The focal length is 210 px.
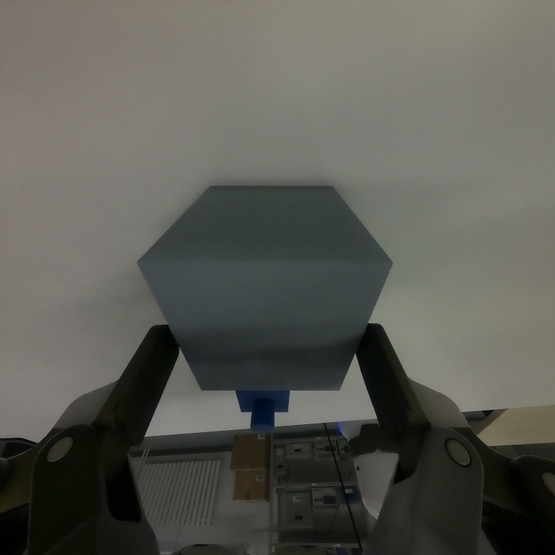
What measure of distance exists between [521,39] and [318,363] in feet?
0.588

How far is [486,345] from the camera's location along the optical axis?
24.7 cm

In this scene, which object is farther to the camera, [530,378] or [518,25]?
[530,378]

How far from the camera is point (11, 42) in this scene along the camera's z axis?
0.096m

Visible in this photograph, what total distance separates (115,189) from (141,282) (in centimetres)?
8.2

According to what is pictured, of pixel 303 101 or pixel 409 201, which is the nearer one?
pixel 303 101

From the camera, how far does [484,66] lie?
10.1 cm

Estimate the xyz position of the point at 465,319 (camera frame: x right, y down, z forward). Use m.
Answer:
(0.199, 0.045, 0.218)

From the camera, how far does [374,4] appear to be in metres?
0.089

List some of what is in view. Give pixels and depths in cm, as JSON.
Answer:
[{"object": "grey hollow block", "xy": [293, 291], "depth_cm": 7.1}]

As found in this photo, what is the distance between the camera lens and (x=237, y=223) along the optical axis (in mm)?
87

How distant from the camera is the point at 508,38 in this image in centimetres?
9.5

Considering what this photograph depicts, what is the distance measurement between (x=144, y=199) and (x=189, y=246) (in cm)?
10.2

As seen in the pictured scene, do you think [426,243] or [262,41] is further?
[426,243]

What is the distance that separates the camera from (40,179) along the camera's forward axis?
0.133 m

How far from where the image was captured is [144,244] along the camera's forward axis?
0.162m

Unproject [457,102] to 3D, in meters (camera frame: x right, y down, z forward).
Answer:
(0.096, -0.093, 0.109)

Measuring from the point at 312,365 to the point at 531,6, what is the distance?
0.615 ft
